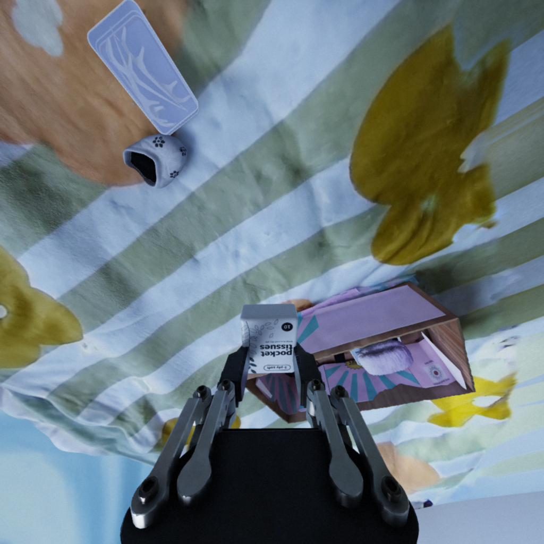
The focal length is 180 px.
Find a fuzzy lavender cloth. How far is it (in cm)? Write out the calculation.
Location: (371, 358)
Edge pixels: (380, 343), (389, 373)
Apparent size = sqrt((389 - 380)^2 + (373 - 343)^2) = 31 px
Real size: about 5.5 cm
Distance = focal length * real size / apparent size = 180 * 5.5 / 31 = 31.9 cm
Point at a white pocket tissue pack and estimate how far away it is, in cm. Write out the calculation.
Location: (270, 341)
Edge pixels: (268, 303), (268, 372)
Apparent size = 372 - 303 = 69 px
Real size: about 6.4 cm
Distance = focal length * real size / apparent size = 180 * 6.4 / 69 = 16.7 cm
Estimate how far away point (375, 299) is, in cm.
29.5
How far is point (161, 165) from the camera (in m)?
0.21
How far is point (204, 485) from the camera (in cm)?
6.1
